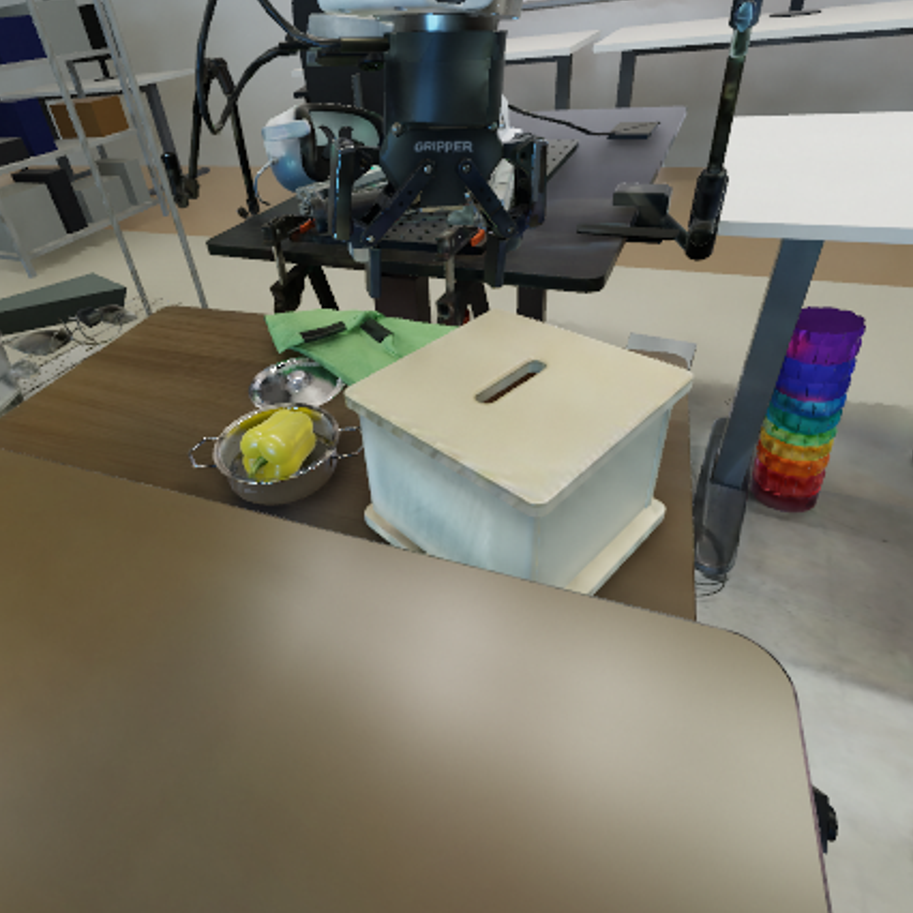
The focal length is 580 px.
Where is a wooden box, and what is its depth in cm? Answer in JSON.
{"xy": [545, 459], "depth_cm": 28.5}
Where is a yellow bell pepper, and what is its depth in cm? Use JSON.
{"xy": [290, 438], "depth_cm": 44.2}
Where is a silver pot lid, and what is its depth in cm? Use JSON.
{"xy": [307, 371], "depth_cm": 58.8}
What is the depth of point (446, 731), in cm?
17.2
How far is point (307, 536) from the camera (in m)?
0.240
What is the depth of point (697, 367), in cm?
171.6
